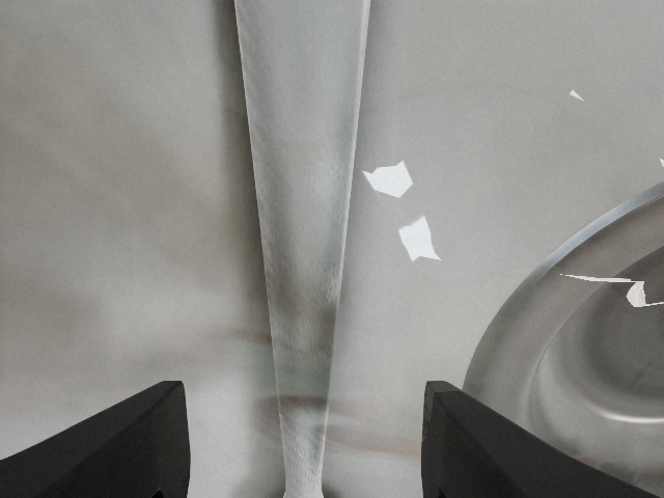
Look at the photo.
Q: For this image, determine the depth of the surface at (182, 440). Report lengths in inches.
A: 3.7 in
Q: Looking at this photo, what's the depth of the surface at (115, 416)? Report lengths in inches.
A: 2.9 in
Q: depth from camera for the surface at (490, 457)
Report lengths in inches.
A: 2.4 in
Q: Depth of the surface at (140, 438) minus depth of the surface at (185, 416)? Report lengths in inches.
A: -0.8 in
